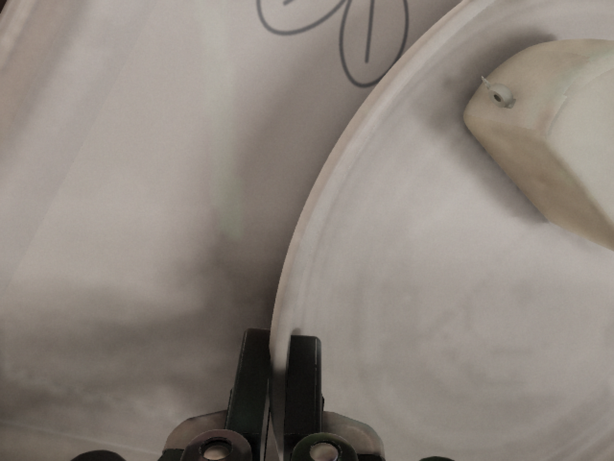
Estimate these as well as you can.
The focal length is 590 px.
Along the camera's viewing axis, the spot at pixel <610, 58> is 12.8 centimeters out.
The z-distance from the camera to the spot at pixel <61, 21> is 11.5 centimeters.
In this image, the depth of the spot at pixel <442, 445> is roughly 19.8 centimeters.
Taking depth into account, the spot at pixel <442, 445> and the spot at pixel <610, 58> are 13.1 centimeters apart.
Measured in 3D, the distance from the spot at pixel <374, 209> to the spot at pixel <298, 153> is 2.5 centimeters.
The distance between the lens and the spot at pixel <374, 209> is 15.5 centimeters.
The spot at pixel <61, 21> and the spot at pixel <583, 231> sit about 14.1 centimeters from each other.
